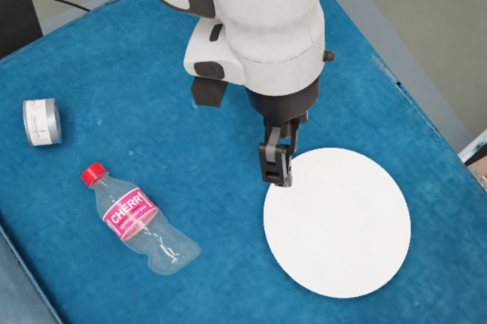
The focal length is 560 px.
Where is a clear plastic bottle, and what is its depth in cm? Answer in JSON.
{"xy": [167, 251], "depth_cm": 66.3}
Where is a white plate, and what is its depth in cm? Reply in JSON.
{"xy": [316, 238], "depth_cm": 75.7}
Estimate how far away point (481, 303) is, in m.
0.780
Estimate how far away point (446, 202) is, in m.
0.815
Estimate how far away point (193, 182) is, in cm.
75.6
